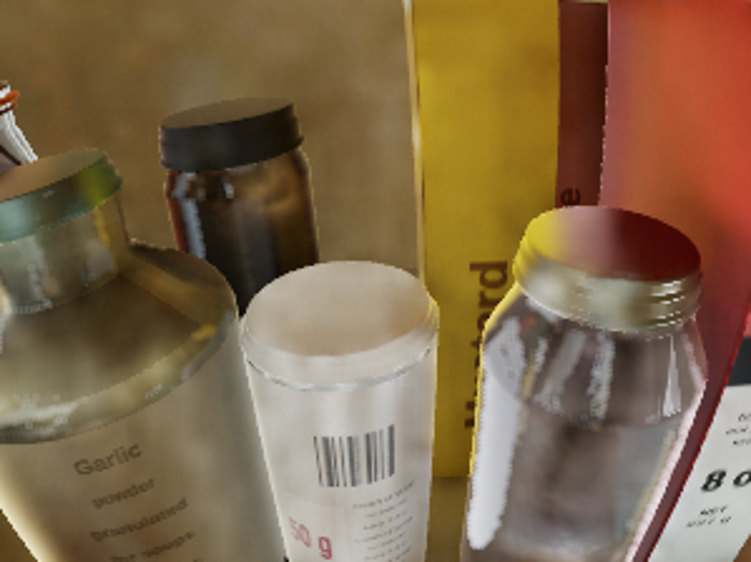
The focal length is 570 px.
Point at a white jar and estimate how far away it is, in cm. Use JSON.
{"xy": [345, 495], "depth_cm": 10.7}
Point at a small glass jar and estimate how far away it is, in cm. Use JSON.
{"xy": [599, 355], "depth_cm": 8.2}
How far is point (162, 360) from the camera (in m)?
0.093
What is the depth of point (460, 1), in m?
0.099
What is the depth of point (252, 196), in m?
0.145
